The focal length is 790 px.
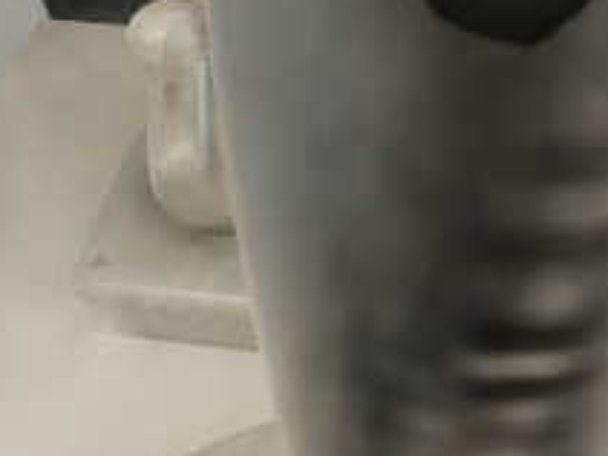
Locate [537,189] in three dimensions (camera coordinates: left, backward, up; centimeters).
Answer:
(-0.6, -1.9, 0.1)

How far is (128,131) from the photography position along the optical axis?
209 millimetres

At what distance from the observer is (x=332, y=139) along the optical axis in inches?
0.80

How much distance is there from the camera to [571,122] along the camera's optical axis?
0.018m

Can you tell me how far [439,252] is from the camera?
21mm

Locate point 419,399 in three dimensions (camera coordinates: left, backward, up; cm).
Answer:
(-0.4, -2.5, -0.6)

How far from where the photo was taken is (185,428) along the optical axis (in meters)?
0.159

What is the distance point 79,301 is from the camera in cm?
17.0

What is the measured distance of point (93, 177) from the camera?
0.200m

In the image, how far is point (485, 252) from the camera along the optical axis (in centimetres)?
2.0

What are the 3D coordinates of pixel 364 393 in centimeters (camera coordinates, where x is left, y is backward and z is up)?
(-0.2, -2.7, -0.6)

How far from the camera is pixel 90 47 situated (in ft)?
0.752
